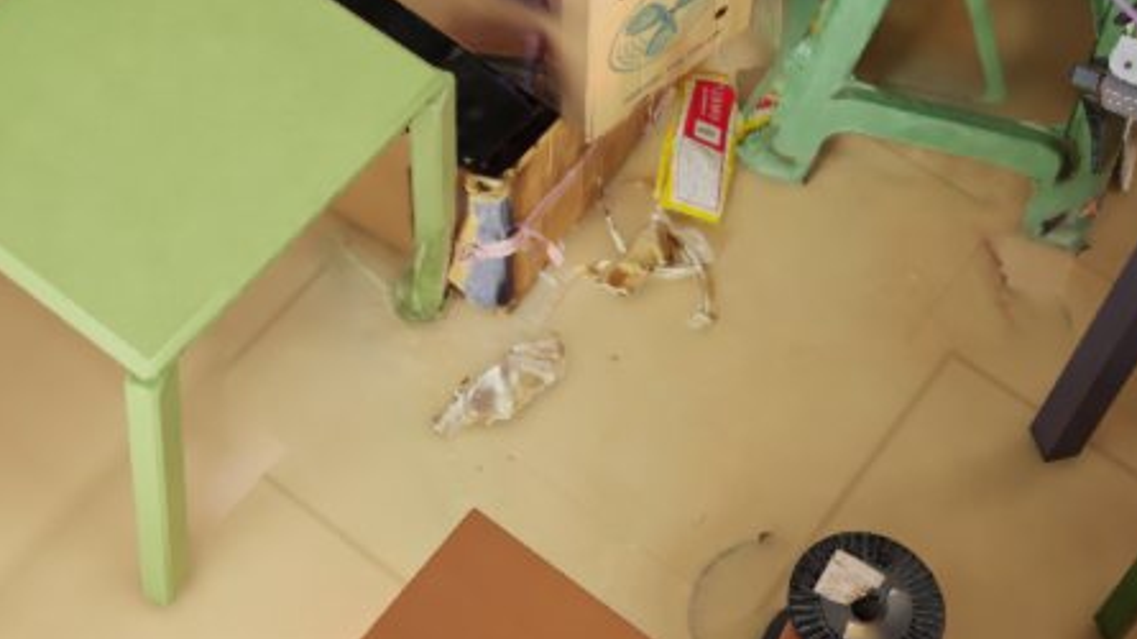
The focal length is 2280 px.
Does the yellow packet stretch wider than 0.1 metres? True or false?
false
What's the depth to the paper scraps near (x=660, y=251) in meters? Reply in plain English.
The paper scraps near (x=660, y=251) lies at roughly 2.6 metres from the camera.
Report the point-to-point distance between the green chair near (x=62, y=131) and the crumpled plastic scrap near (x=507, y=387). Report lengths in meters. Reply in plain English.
The actual distance between the green chair near (x=62, y=131) and the crumpled plastic scrap near (x=507, y=387) is close to 0.6 metres.
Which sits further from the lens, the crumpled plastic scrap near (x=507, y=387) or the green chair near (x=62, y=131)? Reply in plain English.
Comparing the green chair near (x=62, y=131) with the crumpled plastic scrap near (x=507, y=387), the object at greater depth is the crumpled plastic scrap.
